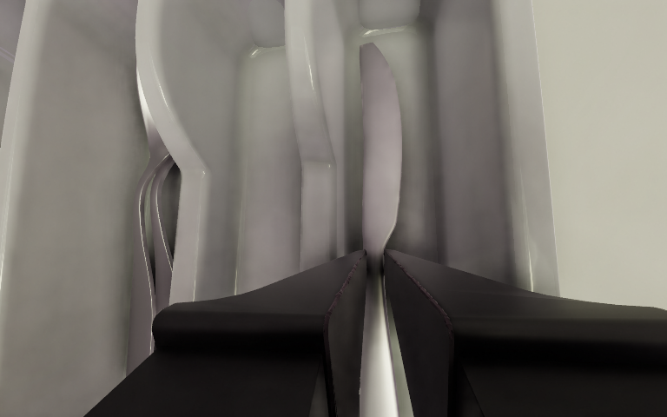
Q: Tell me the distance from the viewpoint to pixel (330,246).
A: Somewhere near 9.8 centimetres.
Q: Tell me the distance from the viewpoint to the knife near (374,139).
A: Somewhere near 12.1 centimetres.
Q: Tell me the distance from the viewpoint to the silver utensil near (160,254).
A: Somewhere near 12.9 centimetres.
